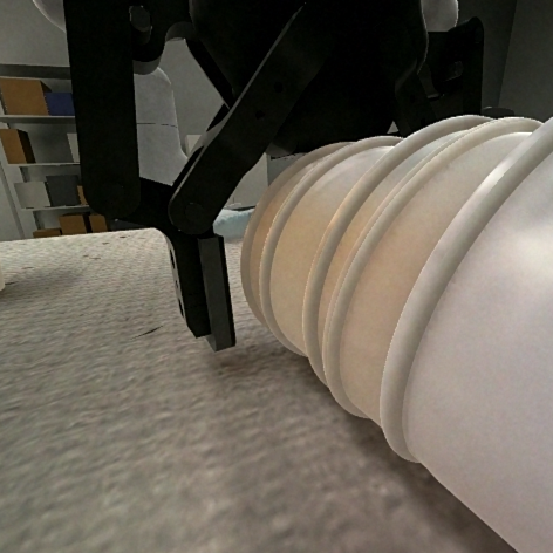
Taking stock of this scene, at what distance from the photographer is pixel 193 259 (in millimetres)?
89

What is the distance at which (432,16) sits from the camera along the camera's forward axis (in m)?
0.560

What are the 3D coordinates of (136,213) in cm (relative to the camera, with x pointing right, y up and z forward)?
(-3.6, 1.6, 7.9)

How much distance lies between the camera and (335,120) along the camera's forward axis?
3.74 inches

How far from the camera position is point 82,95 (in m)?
0.065

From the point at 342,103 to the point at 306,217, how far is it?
0.158 ft

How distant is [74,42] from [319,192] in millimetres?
60

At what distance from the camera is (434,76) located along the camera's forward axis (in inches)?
4.62

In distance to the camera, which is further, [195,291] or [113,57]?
[195,291]

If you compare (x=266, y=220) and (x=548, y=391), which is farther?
(x=266, y=220)

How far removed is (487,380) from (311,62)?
0.082 m

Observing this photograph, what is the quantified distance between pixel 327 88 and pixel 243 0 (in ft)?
0.101

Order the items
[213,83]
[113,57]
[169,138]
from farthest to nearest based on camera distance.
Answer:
[169,138], [213,83], [113,57]

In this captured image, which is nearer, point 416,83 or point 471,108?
point 416,83

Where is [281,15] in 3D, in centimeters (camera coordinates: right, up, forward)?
(0.2, 6.9, 8.1)

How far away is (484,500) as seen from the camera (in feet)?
0.126

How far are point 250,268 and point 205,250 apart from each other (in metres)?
0.015

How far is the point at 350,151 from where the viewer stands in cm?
7.6

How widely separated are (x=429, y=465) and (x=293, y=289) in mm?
42

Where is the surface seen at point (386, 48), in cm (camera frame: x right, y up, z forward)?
(3.2, 6.6, 8.8)

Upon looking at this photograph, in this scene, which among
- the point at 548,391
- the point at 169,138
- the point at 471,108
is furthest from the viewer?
the point at 169,138

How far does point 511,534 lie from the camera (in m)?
0.038

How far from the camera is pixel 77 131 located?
6.6 cm
